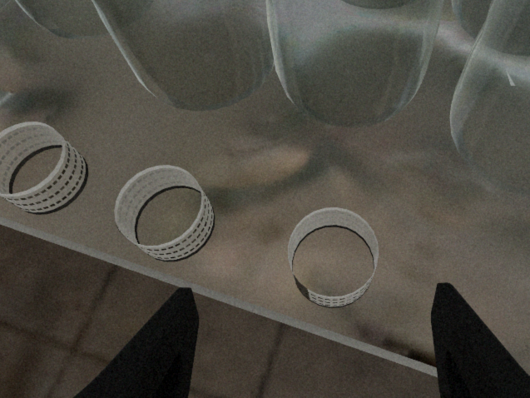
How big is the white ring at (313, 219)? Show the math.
Actual size ≈ 3.7 cm
Edges: (333, 207), (333, 307)
Size in pixels = 307 − 207 = 100 px
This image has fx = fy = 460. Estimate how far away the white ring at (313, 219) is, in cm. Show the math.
Distance from the camera = focal length × actual size / size in pixels = 460 × 3.7 / 100 = 17.0 cm
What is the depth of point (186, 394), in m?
0.110
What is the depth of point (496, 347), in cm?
8.6
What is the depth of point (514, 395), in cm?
7.4
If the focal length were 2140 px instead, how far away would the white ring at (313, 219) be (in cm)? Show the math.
Distance from the camera = focal length × actual size / size in pixels = 2140 × 3.7 / 100 = 79.2 cm
